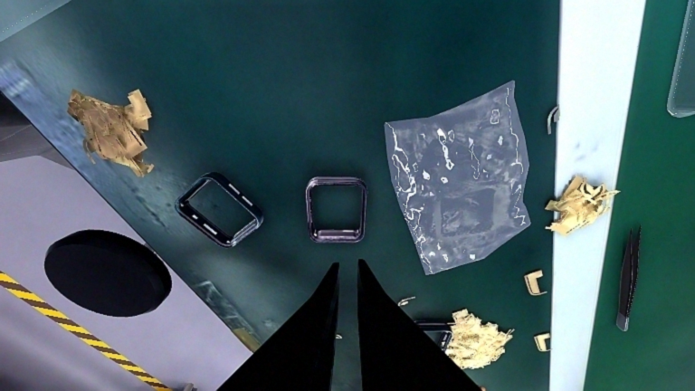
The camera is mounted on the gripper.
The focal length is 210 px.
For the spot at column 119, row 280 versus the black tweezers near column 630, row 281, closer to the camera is the black tweezers near column 630, row 281.
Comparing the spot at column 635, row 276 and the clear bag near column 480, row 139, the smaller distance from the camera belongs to the clear bag near column 480, row 139.
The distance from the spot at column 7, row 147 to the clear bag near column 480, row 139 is 483 mm.
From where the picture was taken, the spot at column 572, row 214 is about 158 mm away.
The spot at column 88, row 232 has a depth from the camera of 554 mm.
